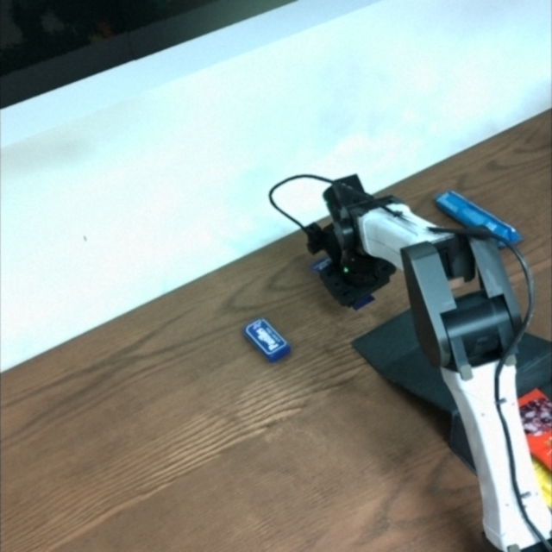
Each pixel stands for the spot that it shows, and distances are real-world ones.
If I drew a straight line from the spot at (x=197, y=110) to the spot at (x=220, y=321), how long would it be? 35.3 cm
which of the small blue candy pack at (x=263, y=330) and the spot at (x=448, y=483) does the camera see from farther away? the small blue candy pack at (x=263, y=330)
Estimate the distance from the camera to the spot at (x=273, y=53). 119.1 cm
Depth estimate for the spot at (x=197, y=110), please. 117.9 cm
